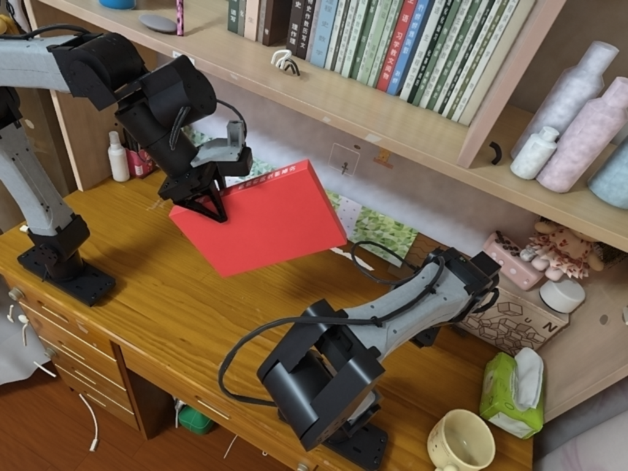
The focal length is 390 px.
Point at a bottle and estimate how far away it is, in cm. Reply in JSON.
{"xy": [580, 136], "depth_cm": 49.3}
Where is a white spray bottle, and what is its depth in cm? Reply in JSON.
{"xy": [121, 157], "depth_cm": 101.0}
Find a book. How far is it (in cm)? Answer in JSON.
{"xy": [297, 205], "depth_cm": 58.6}
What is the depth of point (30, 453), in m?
1.212
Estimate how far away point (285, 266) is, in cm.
97.1
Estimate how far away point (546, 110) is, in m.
0.529
